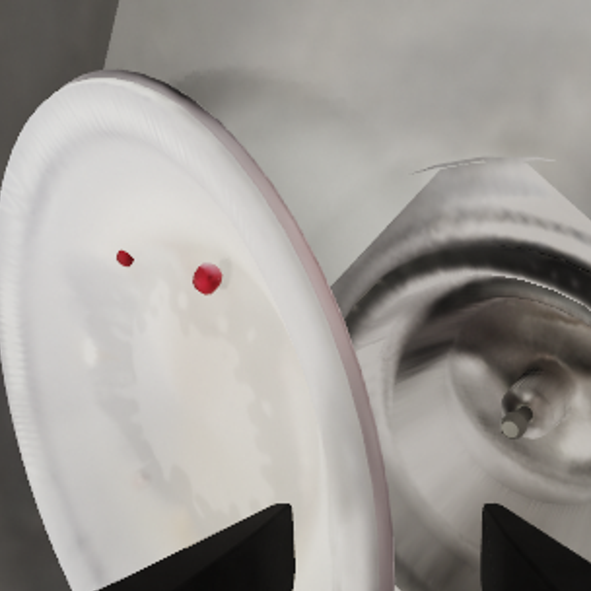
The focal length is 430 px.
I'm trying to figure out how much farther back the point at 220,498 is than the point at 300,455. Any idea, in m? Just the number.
0.028
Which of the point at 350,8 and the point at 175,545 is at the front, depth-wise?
point at 350,8
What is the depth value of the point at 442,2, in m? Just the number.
0.068
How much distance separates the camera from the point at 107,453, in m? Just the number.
0.157
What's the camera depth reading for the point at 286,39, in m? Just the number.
0.093
